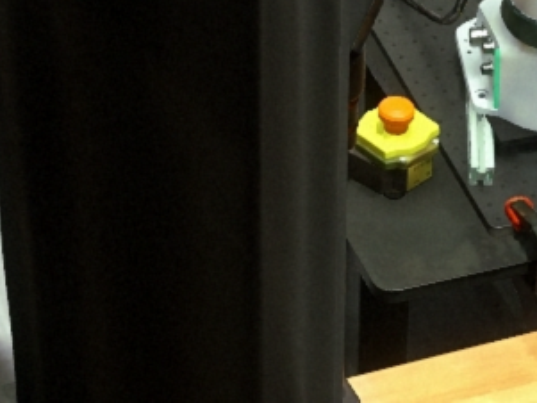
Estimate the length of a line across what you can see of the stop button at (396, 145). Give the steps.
Physical span: about 10.7 cm
Edge pixels: (380, 194), (410, 103)
Apparent span = sqrt((410 - 380)^2 + (194 - 103)^2) = 96 px
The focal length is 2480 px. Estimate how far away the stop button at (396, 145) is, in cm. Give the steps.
Depth = focal length * physical span / apparent span = 2480 * 10.7 / 96 = 276.4 cm
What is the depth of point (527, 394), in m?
2.459
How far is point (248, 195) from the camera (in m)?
1.810
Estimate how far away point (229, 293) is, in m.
1.909
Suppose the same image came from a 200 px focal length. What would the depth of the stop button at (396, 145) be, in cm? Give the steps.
Depth = focal length * physical span / apparent span = 200 * 10.7 / 96 = 22.3 cm
